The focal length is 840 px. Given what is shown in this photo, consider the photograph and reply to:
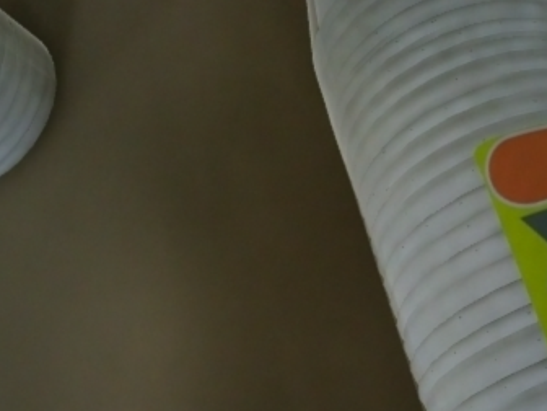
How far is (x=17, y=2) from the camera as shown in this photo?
0.900 ft

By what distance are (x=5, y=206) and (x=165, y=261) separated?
0.187 feet

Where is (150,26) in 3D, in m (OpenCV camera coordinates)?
(-0.033, -0.050, 0.246)

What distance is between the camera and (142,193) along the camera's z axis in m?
0.224

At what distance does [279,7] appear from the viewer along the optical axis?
22.7 centimetres

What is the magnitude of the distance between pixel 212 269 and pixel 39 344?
0.050 m

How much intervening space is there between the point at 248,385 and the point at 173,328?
2.6 cm

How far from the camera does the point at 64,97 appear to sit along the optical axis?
25.0cm

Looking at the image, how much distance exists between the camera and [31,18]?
0.269m

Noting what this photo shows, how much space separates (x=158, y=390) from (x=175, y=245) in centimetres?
3.6

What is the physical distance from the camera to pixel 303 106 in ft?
0.694

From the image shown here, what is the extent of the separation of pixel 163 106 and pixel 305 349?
0.082m

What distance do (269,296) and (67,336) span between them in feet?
0.181

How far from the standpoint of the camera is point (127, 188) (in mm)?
227

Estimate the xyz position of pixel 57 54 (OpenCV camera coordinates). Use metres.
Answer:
(-0.061, -0.043, 0.258)

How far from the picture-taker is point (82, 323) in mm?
216

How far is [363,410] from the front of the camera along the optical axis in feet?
0.572

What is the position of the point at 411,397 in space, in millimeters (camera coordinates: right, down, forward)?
(28, 40, 171)
